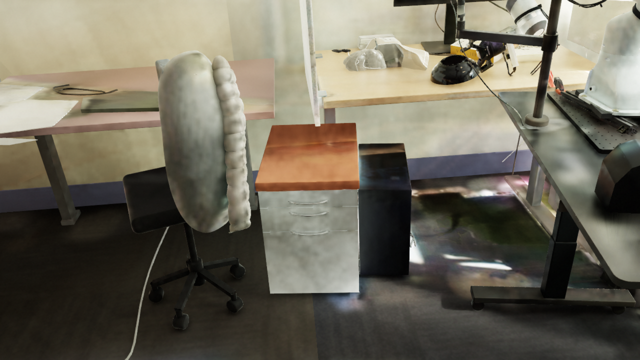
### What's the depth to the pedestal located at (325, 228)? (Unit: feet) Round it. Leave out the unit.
7

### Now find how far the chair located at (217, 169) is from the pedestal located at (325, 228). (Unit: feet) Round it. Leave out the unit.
2

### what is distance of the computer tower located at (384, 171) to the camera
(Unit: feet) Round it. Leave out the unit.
7

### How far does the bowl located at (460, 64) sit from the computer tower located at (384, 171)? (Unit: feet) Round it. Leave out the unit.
2

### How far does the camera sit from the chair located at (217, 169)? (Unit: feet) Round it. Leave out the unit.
6

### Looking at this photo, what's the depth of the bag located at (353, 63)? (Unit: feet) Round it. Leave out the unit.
7

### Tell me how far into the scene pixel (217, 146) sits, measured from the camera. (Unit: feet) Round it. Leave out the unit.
5

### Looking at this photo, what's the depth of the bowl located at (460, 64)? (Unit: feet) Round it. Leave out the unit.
7

